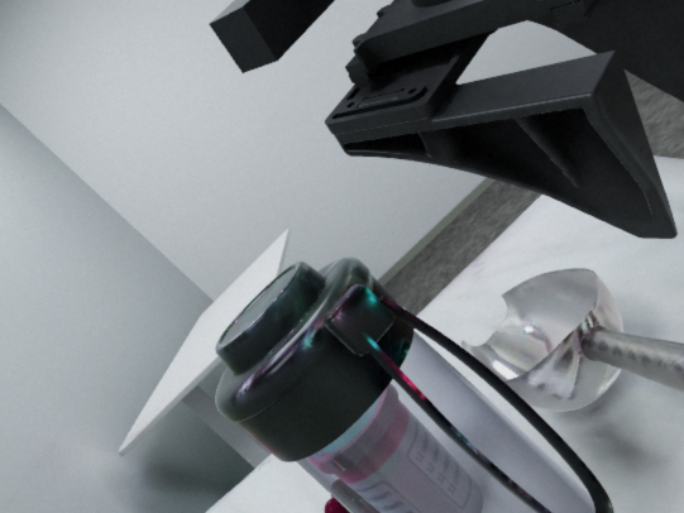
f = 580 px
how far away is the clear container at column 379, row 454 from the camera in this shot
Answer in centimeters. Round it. 20 cm.
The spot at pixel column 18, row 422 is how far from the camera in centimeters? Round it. 158 cm.
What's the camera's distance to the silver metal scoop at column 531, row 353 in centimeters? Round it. 44 cm.
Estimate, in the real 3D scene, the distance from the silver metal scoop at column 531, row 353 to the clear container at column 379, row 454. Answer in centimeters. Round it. 28 cm.
